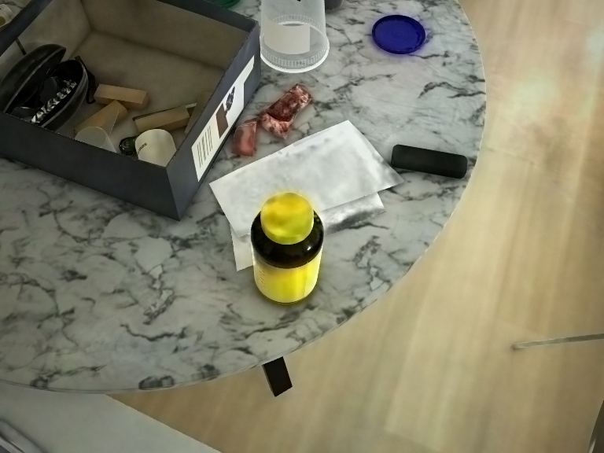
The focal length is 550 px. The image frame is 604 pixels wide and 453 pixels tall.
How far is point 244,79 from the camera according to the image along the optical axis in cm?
78.8

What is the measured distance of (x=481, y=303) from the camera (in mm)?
1482

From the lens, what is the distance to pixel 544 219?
5.299 feet

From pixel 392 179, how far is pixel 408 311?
2.542ft

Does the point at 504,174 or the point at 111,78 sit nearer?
the point at 111,78

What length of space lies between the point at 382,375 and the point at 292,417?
0.246 metres

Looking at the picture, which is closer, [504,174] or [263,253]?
[263,253]

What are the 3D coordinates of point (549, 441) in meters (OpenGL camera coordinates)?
(0.589, -0.512, -1.313)

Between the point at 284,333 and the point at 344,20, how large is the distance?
557 mm

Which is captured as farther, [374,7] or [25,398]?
[374,7]

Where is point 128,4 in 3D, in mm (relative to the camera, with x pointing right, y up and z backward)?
(-263, 337, -835)

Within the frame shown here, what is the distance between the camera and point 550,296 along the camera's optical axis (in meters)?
1.495

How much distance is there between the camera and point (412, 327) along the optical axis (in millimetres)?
1446

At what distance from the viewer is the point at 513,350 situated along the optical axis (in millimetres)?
1421

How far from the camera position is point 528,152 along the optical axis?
1733mm

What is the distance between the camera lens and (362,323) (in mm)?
1450

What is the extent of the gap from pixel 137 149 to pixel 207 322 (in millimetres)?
257
